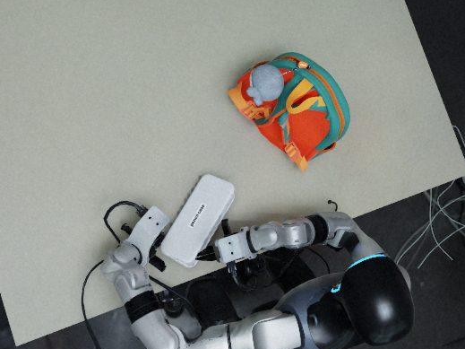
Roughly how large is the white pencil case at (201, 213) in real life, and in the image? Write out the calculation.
Physical size ≈ 20.5 cm
Edges: (174, 260), (223, 179)
Apparent size = √((223 − 174)² + (260 − 179)²) = 95 px
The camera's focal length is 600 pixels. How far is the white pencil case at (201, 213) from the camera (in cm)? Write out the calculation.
Depth = focal length × physical size / apparent size = 600 × 20.5 / 95 = 129.5 cm
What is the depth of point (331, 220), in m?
1.283
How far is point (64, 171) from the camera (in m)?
1.296
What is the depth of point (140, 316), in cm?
108.6
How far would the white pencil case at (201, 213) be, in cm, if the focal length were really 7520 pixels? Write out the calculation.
Depth = focal length × physical size / apparent size = 7520 × 20.5 / 95 = 1622.7 cm
